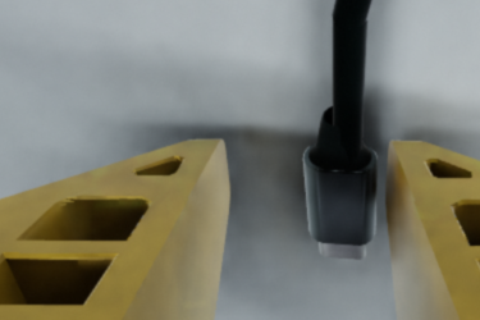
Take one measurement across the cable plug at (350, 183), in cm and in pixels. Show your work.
Physical span ≈ 1.1 cm
Edges: (304, 183), (376, 183)
Span in the image = 376 - 304 = 72 px
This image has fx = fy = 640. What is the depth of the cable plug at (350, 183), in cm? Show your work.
Depth = focal length · physical span / span in the image = 640 · 1.1 / 72 = 9.8 cm
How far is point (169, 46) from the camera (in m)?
0.092
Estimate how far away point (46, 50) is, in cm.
9.4
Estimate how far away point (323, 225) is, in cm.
10.4
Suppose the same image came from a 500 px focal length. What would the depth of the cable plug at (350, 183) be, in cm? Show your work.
Depth = focal length · physical span / span in the image = 500 · 1.1 / 72 = 7.6 cm
